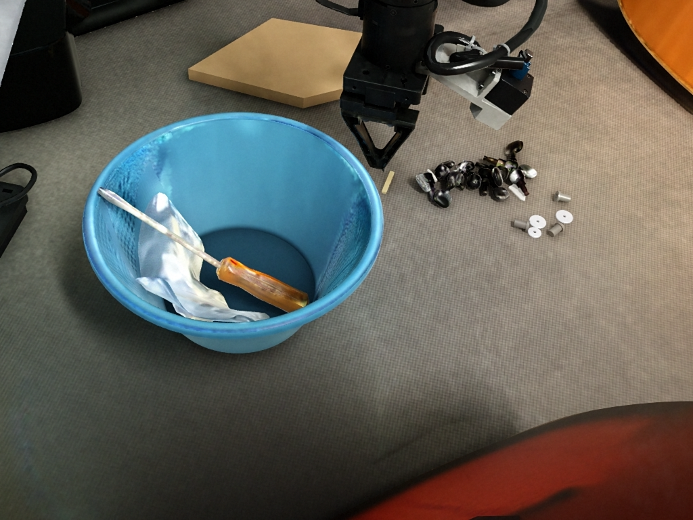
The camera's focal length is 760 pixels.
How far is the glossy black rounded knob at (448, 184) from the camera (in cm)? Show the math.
Physical span ≈ 4.7 cm
Opposite edges: (438, 205), (457, 167)
Span in the image = √((457 - 438)² + (205 - 167)²) = 42 px
Depth = focal length · physical span / span in the image = 760 · 4.7 / 42 = 85.0 cm
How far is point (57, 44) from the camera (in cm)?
76.2
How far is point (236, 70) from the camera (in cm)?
88.8
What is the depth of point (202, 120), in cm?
67.8
